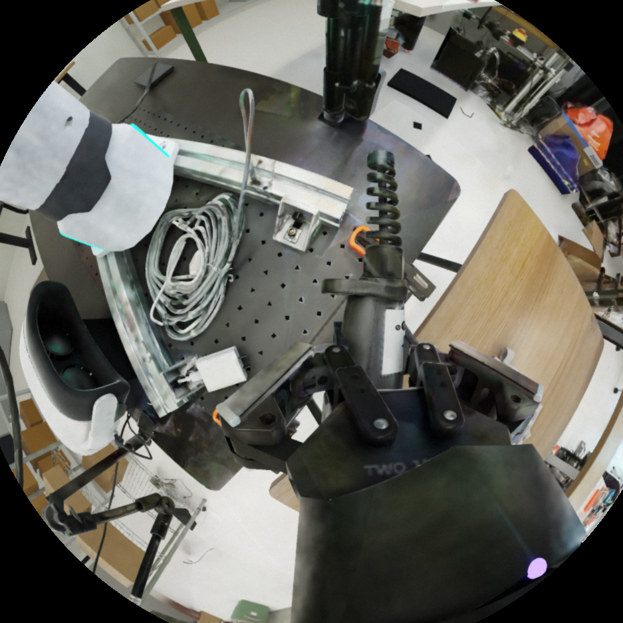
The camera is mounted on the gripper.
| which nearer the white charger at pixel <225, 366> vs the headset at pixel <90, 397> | the headset |
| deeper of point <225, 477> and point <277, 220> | point <225, 477> |
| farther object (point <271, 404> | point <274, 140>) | point <274, 140> |
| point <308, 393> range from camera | 12cm |
